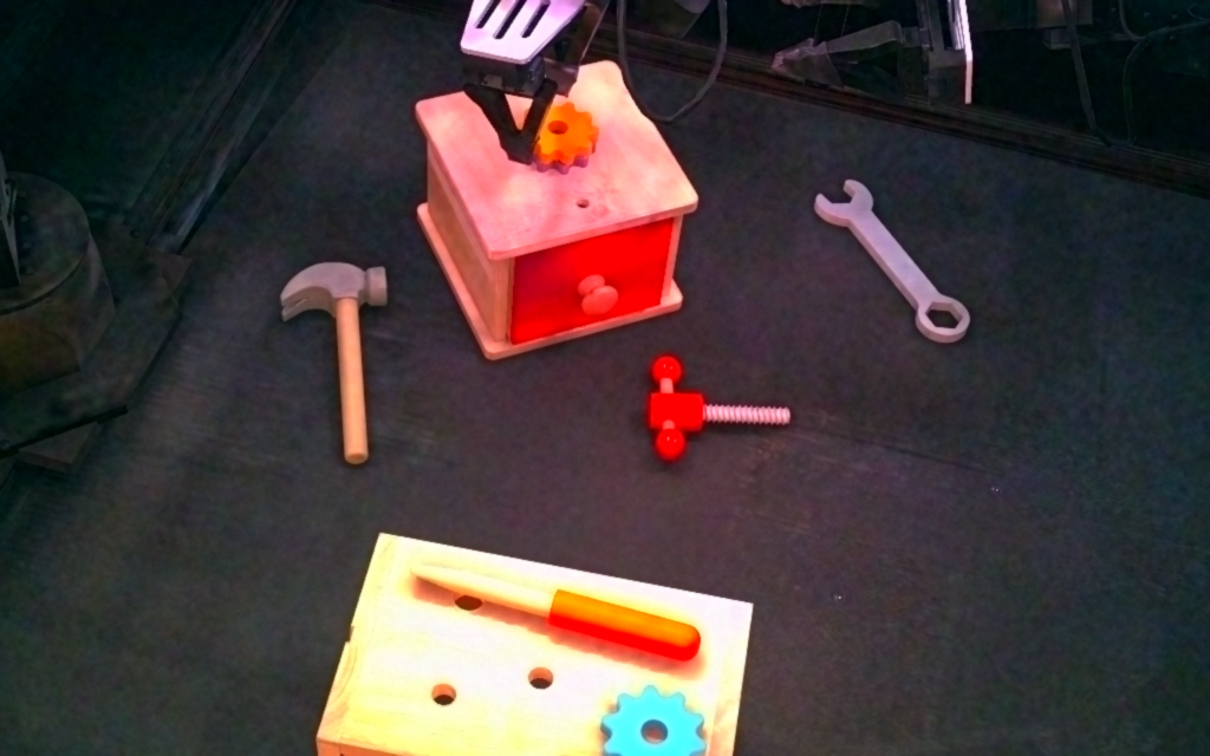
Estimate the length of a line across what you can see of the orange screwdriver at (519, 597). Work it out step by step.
Actual span ~ 15.7 cm
Opposite edges: (410, 568), (699, 647)
Span in the image = sqrt((699 - 410)**2 + (647 - 568)**2) = 300 px
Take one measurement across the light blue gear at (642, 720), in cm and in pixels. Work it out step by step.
Actual span ~ 5.2 cm
Opposite edges: (601, 720), (703, 720)
Span in the image = 703 - 601 = 102 px
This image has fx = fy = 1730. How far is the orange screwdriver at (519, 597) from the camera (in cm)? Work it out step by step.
Depth = focal length * actual span / span in the image = 1730 * 15.7 / 300 = 90.5 cm
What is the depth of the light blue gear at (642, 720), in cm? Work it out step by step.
Depth = focal length * actual span / span in the image = 1730 * 5.2 / 102 = 88.2 cm
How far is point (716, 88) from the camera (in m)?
1.38
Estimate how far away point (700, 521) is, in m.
1.12
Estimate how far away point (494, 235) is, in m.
1.11
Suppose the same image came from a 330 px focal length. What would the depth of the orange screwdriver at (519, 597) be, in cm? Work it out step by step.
Depth = focal length * actual span / span in the image = 330 * 15.7 / 300 = 17.3 cm
